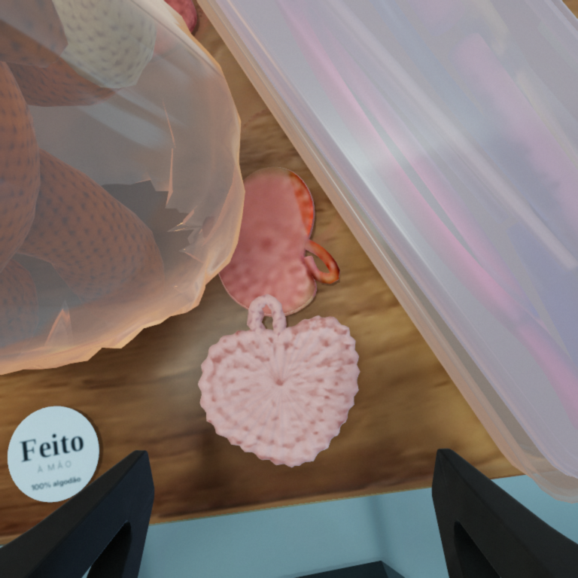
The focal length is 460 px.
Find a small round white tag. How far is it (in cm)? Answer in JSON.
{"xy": [54, 461], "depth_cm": 14.3}
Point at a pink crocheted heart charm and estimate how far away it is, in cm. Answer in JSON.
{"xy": [302, 390], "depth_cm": 14.1}
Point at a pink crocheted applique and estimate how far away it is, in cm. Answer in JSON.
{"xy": [275, 201], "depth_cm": 15.0}
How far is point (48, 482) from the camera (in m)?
0.142
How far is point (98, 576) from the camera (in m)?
0.089
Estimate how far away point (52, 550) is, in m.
0.066
